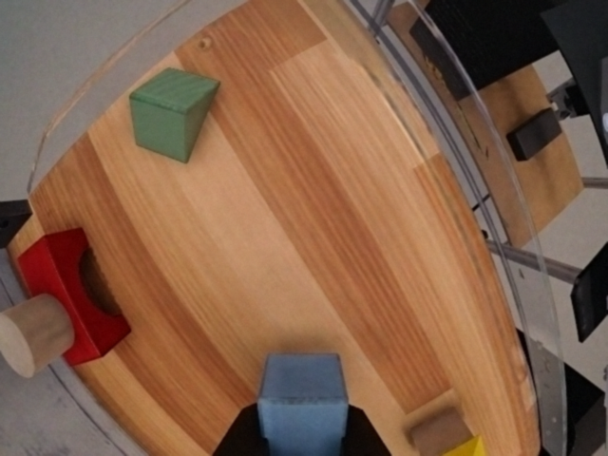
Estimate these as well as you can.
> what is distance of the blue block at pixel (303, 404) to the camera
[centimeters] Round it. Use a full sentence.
In this image, the depth of the blue block at pixel (303, 404) is roughly 8cm.
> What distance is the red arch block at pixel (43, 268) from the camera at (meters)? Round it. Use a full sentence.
The range from the camera to the red arch block at pixel (43, 268) is 0.10m.
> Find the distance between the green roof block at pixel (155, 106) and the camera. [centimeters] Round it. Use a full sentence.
The distance from the camera to the green roof block at pixel (155, 106) is 10cm.
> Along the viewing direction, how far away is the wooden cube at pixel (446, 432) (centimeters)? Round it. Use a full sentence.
The distance from the camera to the wooden cube at pixel (446, 432) is 12cm.
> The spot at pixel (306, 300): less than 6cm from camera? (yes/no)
No
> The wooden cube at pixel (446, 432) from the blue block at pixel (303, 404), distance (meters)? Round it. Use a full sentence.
From the wooden cube at pixel (446, 432) to the blue block at pixel (303, 404) it is 0.11m.
